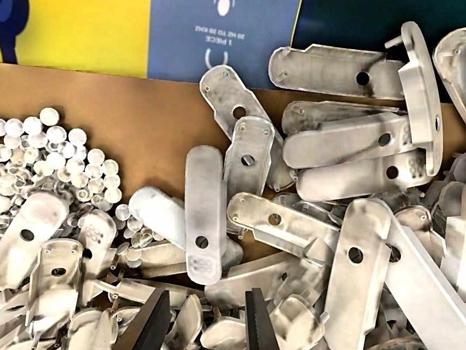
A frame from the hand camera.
Input: The white elongated plastic casing located at [204, 194] within 0.15 m of the fingers' ends?
Output: Yes
Input: Which way is the surface at [168, 182], left or right of the gripper jaws?
Output: Left
Input: Distance from the jaw tips to the surface at [168, 182] along the approach axis?
Output: 0.069 m
Input: The surface at [111, 333] is on the left or the right of the end effector?
Output: Left
